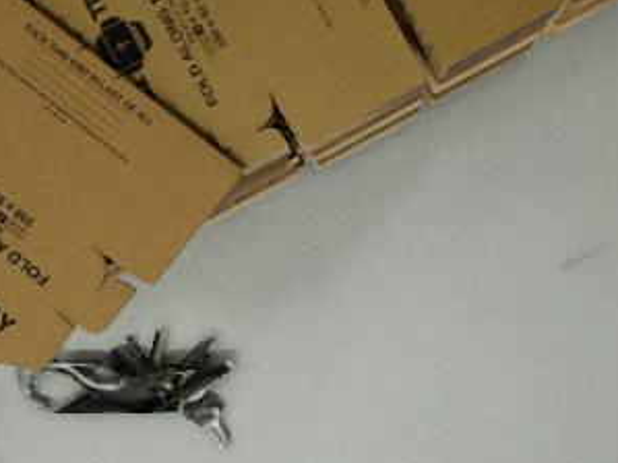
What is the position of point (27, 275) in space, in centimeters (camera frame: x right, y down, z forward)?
(-19.4, 3.1, 60.5)

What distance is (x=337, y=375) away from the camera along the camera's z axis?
0.745m

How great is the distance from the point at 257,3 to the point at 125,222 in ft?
0.601

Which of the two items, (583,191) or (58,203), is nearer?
(58,203)

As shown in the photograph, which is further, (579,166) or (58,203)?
(579,166)

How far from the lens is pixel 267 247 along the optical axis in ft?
2.478

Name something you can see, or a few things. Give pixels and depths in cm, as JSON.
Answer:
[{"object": "brown cardboard blank", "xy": [34, 112], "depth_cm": 61.2}]

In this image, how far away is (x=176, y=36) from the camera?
0.619m

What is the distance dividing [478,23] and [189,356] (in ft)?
1.224

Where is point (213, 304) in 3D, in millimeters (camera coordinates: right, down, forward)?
(-83, 65, 754)

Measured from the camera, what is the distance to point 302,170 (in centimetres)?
75.3

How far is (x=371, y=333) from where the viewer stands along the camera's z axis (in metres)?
0.746

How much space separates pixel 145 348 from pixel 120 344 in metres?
0.022

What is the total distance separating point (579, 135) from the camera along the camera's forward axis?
74.9 cm

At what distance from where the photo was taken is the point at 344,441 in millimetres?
741

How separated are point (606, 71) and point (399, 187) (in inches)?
8.57

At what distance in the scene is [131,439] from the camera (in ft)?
2.459
